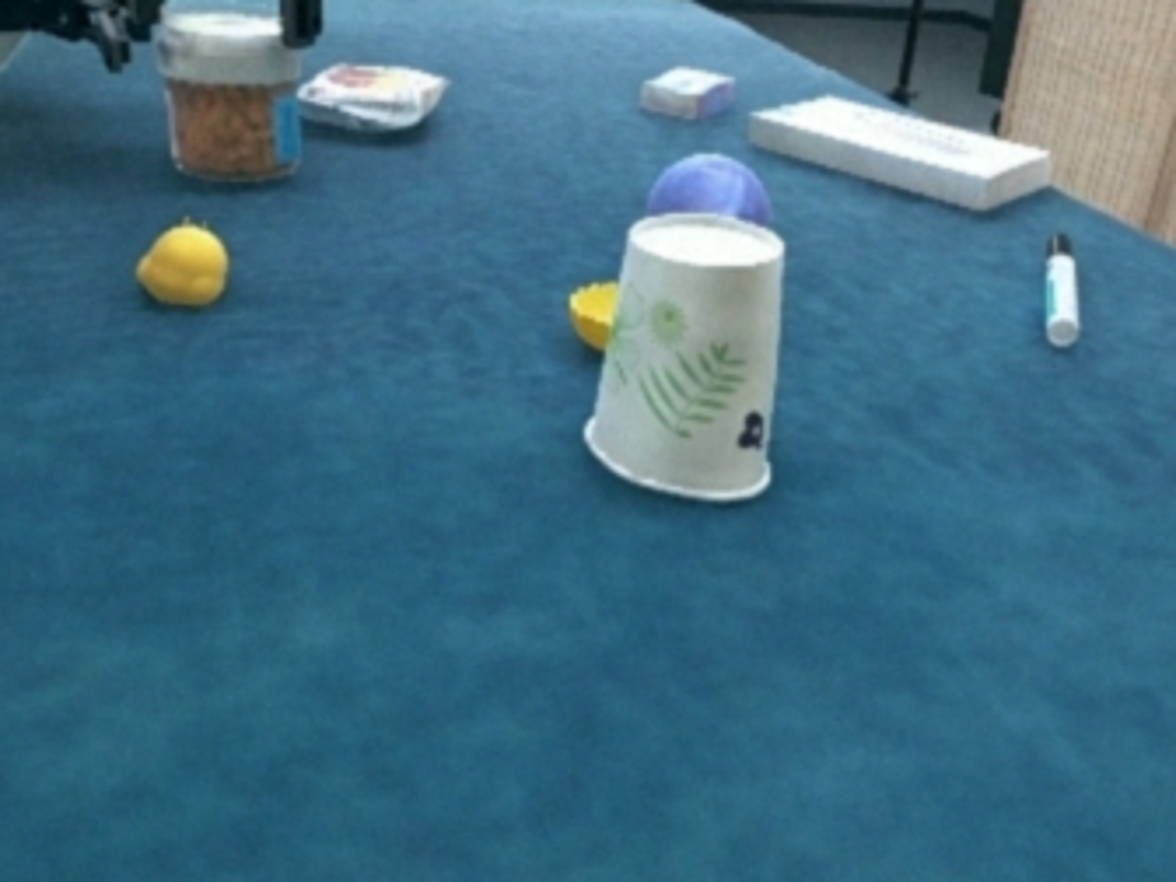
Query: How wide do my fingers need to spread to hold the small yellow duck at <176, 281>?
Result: Close to 3.4 cm.
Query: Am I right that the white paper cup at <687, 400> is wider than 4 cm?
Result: yes
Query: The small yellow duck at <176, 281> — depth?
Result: Approximately 48.5 cm.
